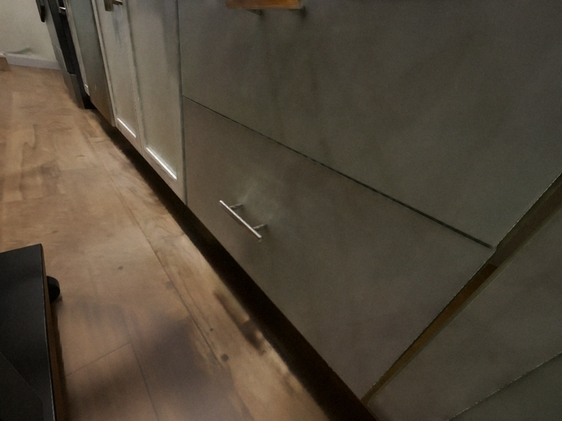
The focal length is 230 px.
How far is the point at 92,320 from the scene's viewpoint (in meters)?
0.48

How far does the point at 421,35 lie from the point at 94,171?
1.24 metres

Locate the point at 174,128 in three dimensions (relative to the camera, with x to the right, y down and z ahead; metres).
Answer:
(-0.280, -0.216, 0.594)

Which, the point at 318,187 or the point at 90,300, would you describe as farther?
the point at 90,300

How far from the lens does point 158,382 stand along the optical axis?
16.27 inches

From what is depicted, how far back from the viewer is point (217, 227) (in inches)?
21.99

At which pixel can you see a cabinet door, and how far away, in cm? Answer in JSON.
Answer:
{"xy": [124, 97], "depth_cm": 91.6}

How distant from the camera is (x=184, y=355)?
0.46 m

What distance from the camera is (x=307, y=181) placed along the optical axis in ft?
1.00

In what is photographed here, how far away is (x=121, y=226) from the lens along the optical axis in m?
0.74

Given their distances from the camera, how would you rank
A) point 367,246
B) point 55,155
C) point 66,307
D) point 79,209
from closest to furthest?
point 367,246, point 66,307, point 79,209, point 55,155

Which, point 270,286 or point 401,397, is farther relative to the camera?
point 270,286

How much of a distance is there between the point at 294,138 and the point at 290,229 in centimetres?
13.9

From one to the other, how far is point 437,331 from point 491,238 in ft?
0.40

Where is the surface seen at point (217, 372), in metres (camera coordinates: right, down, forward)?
(-0.126, 0.319, 0.442)

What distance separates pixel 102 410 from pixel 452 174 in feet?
1.94

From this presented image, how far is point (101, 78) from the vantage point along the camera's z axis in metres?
1.08

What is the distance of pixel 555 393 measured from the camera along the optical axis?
0.18 metres
